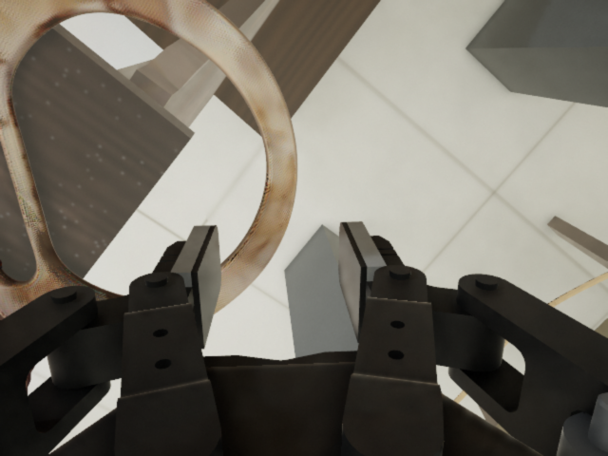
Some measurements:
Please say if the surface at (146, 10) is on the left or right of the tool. Left
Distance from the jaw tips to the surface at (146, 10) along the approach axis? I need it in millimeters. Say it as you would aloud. Fifty-four millimetres
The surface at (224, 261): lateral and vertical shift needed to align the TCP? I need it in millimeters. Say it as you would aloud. Left: twenty-four millimetres; down: twenty-six millimetres
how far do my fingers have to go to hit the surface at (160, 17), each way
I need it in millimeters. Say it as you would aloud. Left: forty-two millimetres; up: seventy-two millimetres; forward: fifty-four millimetres
